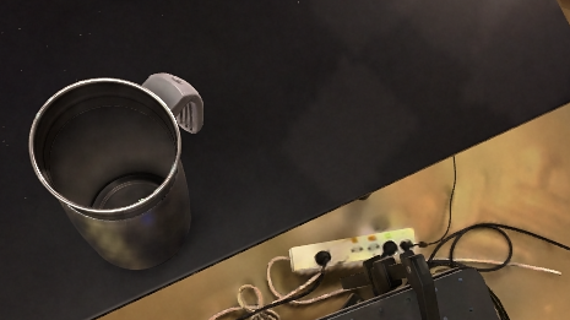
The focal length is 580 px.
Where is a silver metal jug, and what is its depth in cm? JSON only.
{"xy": [140, 226], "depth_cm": 38.9}
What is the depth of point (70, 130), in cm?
38.9
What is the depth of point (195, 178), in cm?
57.8
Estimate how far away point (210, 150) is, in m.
0.589
